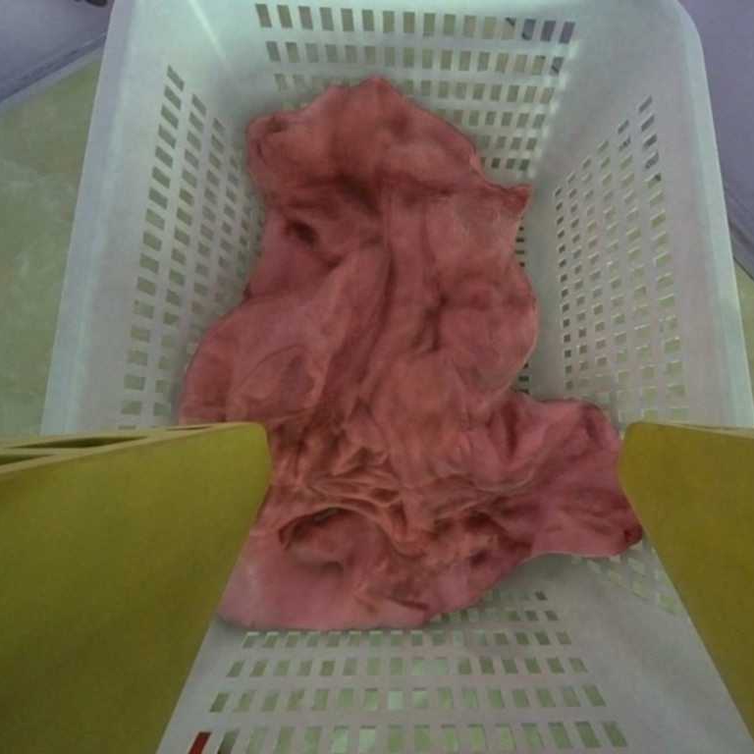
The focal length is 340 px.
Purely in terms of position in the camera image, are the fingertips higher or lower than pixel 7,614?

higher

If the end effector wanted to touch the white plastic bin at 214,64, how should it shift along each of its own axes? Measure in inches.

left by 4.5, up by 5.2, forward by 6.5

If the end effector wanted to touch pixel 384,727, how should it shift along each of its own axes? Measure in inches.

left by 0.8, down by 5.2, forward by 0.6

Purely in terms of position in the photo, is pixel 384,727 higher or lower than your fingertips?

lower

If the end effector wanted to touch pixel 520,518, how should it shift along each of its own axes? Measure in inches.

right by 2.1, down by 4.3, forward by 3.9

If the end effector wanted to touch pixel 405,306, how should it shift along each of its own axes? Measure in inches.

left by 0.6, up by 0.3, forward by 5.9

